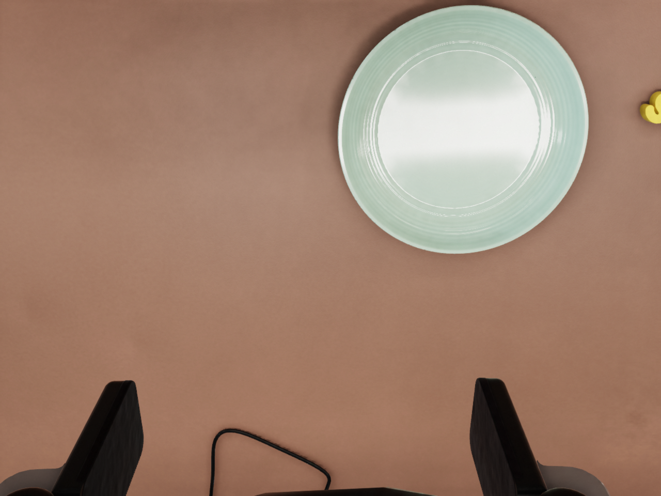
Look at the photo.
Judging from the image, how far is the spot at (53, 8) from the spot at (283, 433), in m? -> 0.444m
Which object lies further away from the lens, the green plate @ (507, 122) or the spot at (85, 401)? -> the spot at (85, 401)
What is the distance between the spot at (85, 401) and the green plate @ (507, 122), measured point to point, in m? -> 0.489m
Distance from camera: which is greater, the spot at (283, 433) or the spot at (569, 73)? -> the spot at (283, 433)
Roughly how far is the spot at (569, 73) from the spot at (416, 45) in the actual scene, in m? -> 0.120m
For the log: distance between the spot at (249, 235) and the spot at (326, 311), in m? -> 0.102m
